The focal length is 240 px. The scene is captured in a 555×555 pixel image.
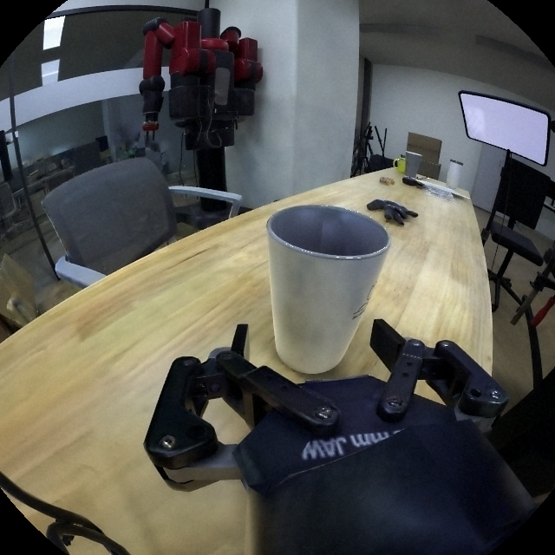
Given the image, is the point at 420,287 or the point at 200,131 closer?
the point at 420,287

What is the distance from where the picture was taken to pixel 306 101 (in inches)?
54.82

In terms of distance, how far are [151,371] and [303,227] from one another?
194 millimetres

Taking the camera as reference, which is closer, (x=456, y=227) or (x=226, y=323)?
(x=226, y=323)

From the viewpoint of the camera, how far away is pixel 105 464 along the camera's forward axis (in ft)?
0.377

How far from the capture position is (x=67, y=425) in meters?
0.131

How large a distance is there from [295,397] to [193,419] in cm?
3.6

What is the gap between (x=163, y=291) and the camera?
29.3cm

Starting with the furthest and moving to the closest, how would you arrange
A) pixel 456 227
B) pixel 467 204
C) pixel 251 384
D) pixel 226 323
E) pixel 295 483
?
pixel 467 204, pixel 456 227, pixel 226 323, pixel 251 384, pixel 295 483

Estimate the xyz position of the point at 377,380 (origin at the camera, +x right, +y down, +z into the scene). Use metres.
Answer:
(0.043, 0.045, 0.091)

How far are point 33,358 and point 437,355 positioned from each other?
1.333 ft

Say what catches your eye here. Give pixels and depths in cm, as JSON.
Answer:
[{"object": "cup", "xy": [413, 161], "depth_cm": 96.5}, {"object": "black glove", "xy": [388, 205], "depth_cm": 53.9}, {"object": "mug", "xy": [313, 284], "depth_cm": 13.6}, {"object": "white tumbler", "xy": [453, 176], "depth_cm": 99.3}, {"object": "office chair", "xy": [107, 232], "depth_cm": 54.5}]

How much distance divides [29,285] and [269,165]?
6.095 ft

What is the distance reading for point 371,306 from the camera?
27.8cm

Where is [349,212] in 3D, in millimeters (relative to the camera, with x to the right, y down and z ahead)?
(58, -52, 182)

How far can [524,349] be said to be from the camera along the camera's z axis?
889mm

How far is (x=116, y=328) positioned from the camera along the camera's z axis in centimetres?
23.6

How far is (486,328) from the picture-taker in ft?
0.773
